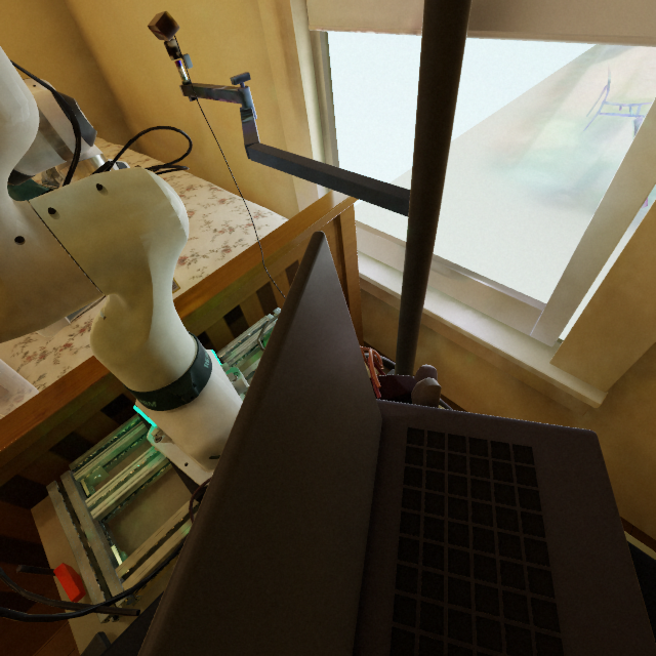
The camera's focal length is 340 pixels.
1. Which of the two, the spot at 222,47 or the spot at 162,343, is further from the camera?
The spot at 222,47
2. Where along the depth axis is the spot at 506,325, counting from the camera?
102.4 cm
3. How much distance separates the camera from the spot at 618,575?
26.2 cm
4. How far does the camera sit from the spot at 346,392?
23.6 cm
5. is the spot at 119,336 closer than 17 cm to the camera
No
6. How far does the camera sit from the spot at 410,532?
29.5 cm
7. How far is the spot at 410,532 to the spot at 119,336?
37.8 cm
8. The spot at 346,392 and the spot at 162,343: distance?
29.9 cm
